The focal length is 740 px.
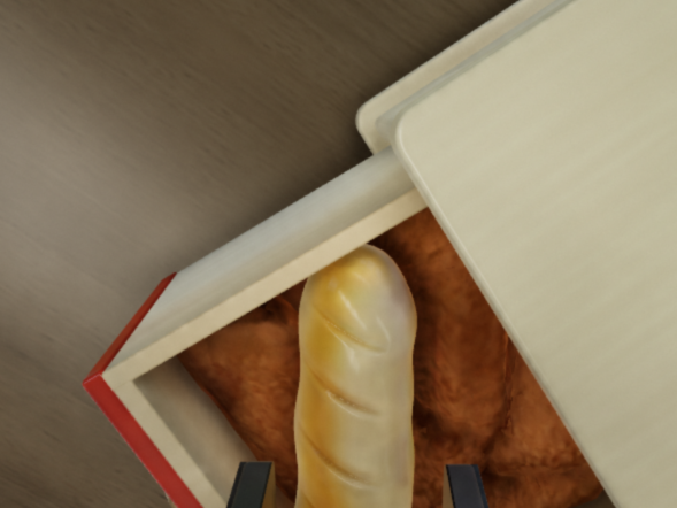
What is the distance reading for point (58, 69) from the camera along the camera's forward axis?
250 millimetres

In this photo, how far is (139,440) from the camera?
0.187 m

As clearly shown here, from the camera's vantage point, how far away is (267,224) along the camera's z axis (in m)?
0.248

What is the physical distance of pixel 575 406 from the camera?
0.559 ft

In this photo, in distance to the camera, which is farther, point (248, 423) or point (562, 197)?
point (248, 423)

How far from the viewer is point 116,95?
254 mm

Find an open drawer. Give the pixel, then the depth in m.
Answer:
[260, 256], 0.202 m

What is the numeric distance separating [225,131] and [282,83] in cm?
2.6

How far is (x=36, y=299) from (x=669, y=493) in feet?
0.692

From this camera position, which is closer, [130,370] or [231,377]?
[130,370]

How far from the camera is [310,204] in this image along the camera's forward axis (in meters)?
0.235

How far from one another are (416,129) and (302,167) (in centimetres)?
11.4

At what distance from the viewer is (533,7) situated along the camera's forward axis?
249 mm

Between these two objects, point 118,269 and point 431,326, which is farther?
point 118,269

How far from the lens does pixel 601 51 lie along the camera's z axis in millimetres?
154

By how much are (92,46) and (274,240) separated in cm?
9.8

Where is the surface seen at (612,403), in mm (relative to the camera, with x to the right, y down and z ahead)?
(64, 35, 171)

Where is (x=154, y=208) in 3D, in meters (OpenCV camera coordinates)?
(-0.064, -0.016, 0.262)
